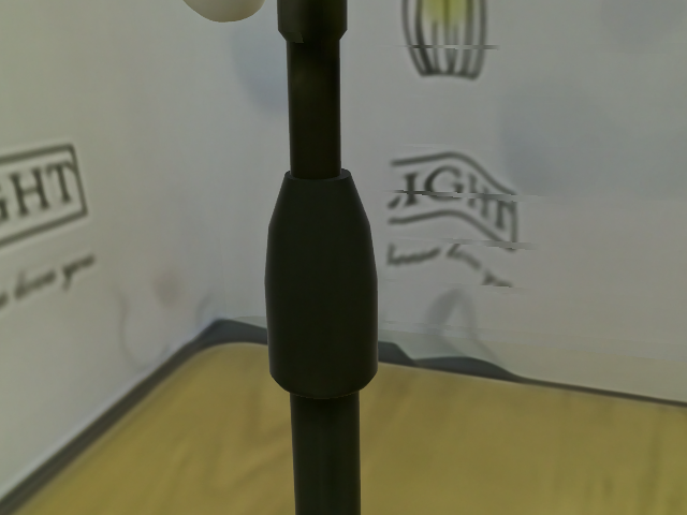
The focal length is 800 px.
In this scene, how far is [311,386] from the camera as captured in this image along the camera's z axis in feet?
0.544

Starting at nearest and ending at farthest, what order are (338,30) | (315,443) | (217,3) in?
(338,30) → (315,443) → (217,3)

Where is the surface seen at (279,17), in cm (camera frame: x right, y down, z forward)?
(-1.2, -4.5, 15.0)

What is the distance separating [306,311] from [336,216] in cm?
2.0

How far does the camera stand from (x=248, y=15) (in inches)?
8.73

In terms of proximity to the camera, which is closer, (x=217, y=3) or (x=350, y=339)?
(x=350, y=339)

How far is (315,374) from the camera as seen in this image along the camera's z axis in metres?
0.165

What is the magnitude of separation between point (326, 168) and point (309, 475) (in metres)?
0.070

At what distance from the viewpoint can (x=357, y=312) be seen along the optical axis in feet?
0.535

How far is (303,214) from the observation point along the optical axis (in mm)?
157

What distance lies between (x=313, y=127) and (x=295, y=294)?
3.3 centimetres

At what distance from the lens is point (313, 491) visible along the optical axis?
18.0 centimetres

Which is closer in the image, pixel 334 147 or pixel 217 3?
pixel 334 147

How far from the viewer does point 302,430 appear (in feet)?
0.578

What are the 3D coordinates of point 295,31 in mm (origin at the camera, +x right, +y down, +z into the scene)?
(-9, -42, 147)

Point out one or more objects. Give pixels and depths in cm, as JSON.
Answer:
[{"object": "black microphone stand", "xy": [304, 348], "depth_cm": 16.3}]

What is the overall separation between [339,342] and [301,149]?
0.131 feet

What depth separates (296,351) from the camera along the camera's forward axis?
164 millimetres
